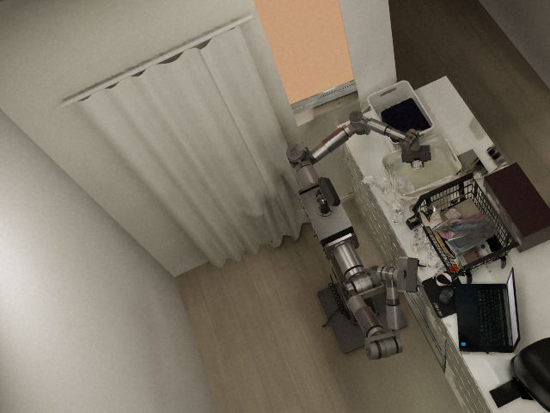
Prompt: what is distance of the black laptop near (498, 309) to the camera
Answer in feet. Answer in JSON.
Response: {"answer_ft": 10.3}

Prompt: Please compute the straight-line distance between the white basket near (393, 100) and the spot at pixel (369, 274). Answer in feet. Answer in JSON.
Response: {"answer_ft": 4.1}

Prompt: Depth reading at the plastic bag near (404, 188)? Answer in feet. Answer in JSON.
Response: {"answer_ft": 11.4}

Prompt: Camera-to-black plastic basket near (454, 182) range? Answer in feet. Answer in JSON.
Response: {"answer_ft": 10.6}

